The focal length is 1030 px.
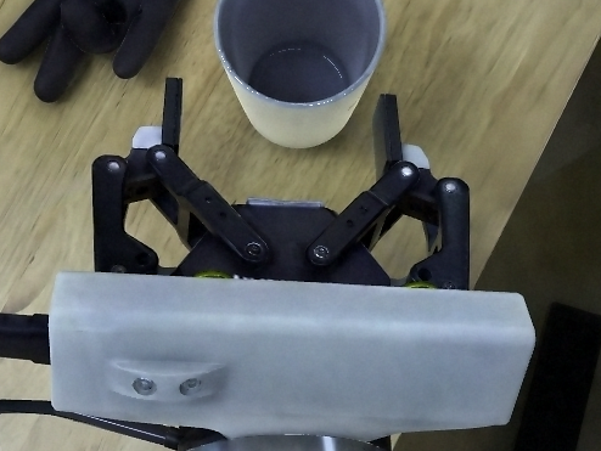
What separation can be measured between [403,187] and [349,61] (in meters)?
0.20

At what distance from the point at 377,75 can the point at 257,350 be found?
1.237 ft

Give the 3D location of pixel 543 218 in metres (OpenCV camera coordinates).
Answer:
(0.307, -0.009, 1.305)

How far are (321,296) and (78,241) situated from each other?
35.6 centimetres

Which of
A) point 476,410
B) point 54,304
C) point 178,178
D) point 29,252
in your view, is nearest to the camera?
point 54,304

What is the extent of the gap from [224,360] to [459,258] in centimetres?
14.7

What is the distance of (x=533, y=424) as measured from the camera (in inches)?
47.23

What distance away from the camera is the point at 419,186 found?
424mm

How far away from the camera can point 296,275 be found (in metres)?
0.39

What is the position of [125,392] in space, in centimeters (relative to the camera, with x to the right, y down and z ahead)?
(-4.7, 4.5, 28.2)

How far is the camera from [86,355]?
276mm

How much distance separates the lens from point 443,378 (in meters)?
0.29

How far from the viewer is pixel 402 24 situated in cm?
63.6

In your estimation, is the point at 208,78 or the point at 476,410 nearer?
the point at 476,410

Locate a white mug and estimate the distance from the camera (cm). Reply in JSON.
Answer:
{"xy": [292, 18], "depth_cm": 58.9}

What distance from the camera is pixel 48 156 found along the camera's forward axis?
0.62 meters

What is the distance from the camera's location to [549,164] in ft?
4.32

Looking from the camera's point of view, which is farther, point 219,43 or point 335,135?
point 335,135
